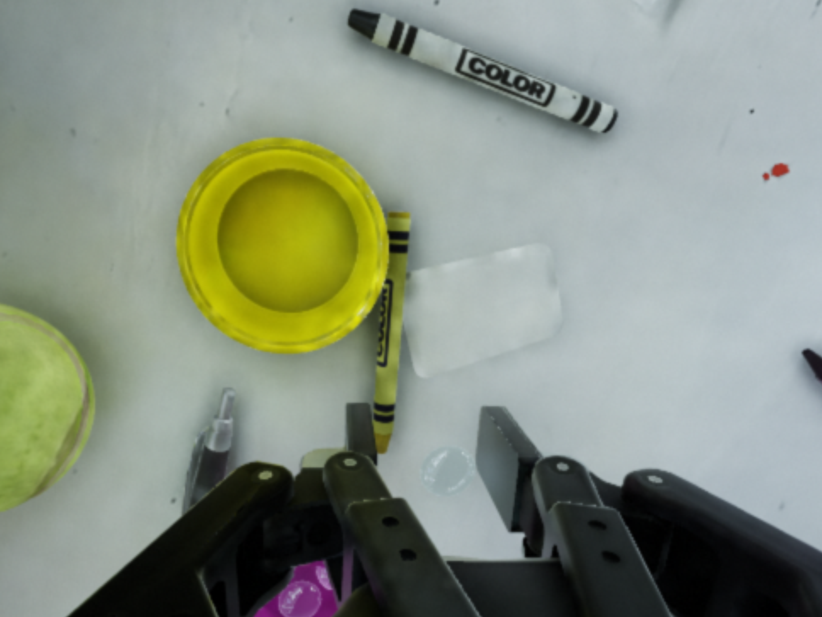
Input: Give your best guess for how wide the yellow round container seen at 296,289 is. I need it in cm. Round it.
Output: 6 cm.
